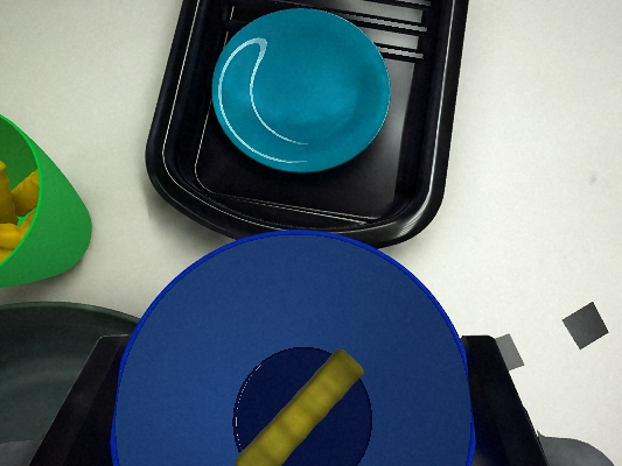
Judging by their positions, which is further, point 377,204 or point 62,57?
point 62,57

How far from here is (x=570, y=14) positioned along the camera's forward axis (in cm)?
30.8

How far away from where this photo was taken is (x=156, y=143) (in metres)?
0.26

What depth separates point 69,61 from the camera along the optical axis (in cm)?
30.4

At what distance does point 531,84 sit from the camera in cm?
29.9

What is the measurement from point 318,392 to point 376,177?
0.490 feet

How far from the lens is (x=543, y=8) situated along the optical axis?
0.31 meters

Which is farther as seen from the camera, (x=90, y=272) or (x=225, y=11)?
(x=225, y=11)

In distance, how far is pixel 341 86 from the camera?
29.3 centimetres

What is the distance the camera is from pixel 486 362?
0.10 meters

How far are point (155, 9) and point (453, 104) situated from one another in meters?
0.19

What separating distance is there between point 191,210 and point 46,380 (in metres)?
0.12

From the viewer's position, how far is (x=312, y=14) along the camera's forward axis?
293 mm

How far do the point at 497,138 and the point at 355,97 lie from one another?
0.09 metres

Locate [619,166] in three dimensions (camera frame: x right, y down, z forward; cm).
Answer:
(17.6, -3.8, 28.9)

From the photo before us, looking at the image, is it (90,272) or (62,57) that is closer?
(90,272)

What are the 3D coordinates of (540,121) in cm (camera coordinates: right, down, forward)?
(13.4, -6.5, 29.5)
